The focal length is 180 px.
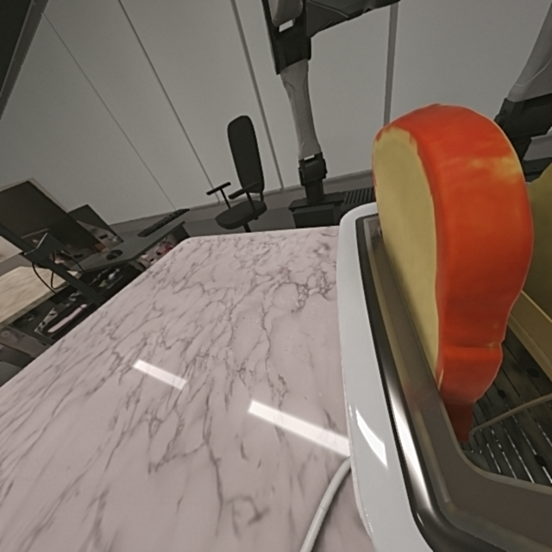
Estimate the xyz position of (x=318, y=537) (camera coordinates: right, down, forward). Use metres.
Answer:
(0.034, 0.209, 0.143)

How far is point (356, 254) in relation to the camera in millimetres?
122

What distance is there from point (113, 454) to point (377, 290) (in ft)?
1.228

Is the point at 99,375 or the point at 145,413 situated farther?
the point at 99,375

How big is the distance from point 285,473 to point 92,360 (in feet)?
1.483

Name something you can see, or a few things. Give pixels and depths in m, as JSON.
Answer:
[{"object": "white power cord", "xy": [310, 534], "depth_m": 0.137}]

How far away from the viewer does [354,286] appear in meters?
0.102

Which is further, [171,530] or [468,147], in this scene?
[171,530]

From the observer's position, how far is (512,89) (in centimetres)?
34.5

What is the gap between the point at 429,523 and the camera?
4.3 centimetres

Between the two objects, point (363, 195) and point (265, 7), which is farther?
point (363, 195)

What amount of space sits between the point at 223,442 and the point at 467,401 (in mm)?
243

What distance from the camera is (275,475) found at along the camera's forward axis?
175 millimetres

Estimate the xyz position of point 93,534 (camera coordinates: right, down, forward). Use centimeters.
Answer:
(-18.7, 26.5, 18.4)

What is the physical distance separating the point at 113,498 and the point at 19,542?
4.33 inches

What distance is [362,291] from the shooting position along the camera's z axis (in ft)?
0.323

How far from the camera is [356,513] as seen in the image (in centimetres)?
14.6

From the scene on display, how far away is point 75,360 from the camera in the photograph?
0.400m
